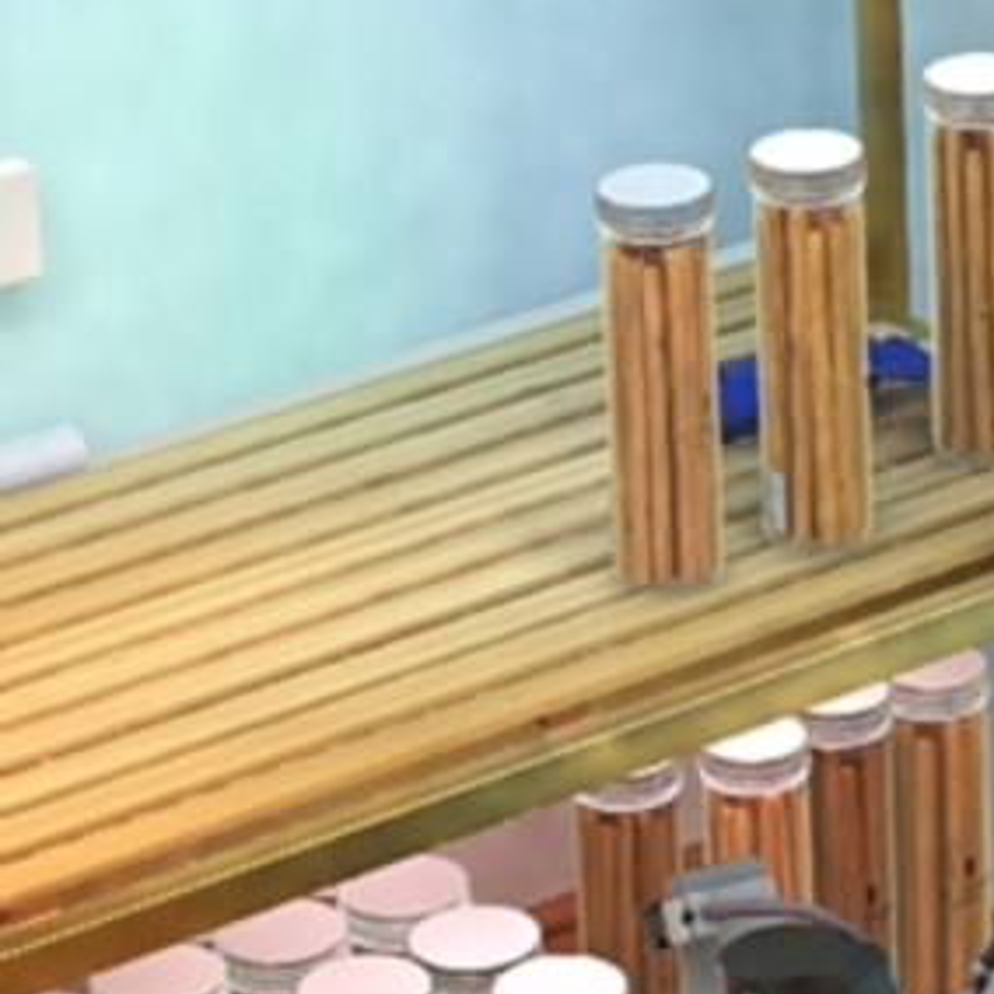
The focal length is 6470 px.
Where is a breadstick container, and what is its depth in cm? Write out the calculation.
Pixel: (659, 411)
Opposite edges: (606, 409), (717, 405)
Span in pixels = sqrt((717 - 606)^2 + (409 - 405)^2) = 111 px
Real span: about 5.2 cm
Depth = focal length * real span / span in pixels = 6470 * 5.2 / 111 = 303.1 cm
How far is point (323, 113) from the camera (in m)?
3.316
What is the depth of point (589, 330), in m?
3.386
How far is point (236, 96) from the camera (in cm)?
327.6
